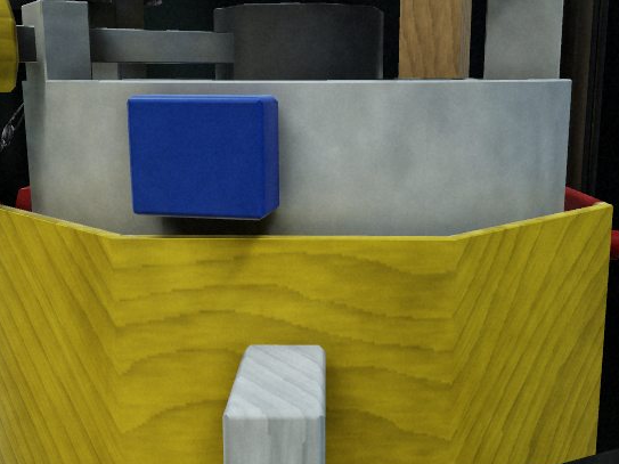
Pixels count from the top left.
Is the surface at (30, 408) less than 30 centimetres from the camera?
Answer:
Yes
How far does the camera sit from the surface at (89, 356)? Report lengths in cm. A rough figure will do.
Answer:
12
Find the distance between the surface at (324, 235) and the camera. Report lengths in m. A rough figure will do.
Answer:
0.12
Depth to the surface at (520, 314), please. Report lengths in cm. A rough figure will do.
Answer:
13
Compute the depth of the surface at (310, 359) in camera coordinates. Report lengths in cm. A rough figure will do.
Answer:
11
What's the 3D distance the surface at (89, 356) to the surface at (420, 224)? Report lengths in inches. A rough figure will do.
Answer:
2
